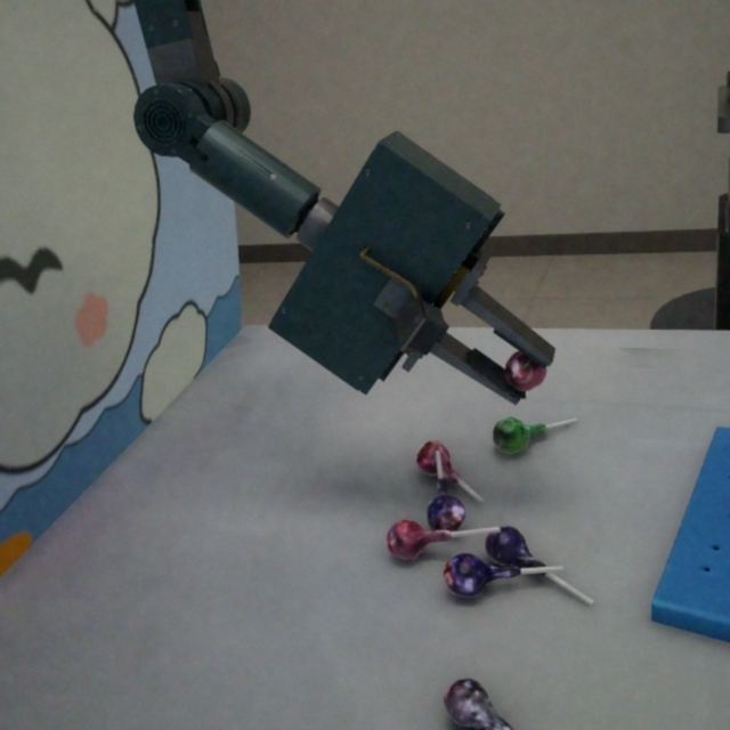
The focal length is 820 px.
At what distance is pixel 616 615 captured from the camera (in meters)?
0.490

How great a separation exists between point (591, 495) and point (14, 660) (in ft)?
1.353

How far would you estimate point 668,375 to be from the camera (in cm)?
72.3

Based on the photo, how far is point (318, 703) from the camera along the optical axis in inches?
18.43

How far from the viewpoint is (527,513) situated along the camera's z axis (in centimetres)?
58.7

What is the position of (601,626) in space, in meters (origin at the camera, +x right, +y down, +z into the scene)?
(0.140, 0.155, 0.484)

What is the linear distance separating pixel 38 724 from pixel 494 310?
37.6 cm

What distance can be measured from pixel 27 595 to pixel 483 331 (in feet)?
1.643

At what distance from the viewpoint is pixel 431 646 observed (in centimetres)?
49.2

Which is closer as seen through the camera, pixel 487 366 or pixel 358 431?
pixel 487 366

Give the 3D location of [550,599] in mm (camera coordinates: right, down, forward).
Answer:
(116, 146, 510)

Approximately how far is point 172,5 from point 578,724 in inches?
19.66

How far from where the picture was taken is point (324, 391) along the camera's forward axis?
2.629 ft

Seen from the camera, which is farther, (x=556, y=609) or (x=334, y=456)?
(x=334, y=456)

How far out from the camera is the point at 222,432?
762 millimetres

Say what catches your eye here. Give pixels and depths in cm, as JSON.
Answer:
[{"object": "pink lollipop", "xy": [517, 366], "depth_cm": 52.8}, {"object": "purple lollipop", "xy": [465, 569], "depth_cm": 51.0}, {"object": "green lollipop", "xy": [507, 440], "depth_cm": 64.1}]

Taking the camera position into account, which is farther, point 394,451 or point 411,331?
point 394,451

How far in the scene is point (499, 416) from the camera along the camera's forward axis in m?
0.708
